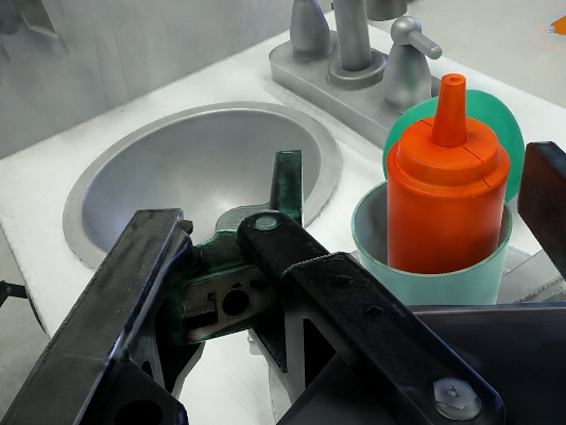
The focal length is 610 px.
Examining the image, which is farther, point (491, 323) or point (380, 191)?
point (380, 191)

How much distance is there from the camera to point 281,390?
0.234m

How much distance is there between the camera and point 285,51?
0.438 metres

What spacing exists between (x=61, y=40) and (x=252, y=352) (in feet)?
0.901

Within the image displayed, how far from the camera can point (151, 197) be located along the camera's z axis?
0.419 m

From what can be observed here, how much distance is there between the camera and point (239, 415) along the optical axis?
242 millimetres

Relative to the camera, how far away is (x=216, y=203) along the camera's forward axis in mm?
432

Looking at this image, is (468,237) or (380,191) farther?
(380,191)

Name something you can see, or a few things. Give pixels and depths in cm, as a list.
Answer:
- faucet handle [313, 30]: 40.8 cm

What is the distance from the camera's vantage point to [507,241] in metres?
0.177

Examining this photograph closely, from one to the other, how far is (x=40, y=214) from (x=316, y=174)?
16.7 centimetres

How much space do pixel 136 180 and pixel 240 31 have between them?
0.493 ft

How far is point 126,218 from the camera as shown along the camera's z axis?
402mm

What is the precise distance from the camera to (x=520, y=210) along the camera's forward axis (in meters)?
0.168

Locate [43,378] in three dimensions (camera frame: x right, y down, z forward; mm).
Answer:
(-31, 22, 81)

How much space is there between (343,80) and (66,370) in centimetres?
32.3

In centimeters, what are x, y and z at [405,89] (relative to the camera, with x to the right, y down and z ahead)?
(6.8, -6.8, 34.1)
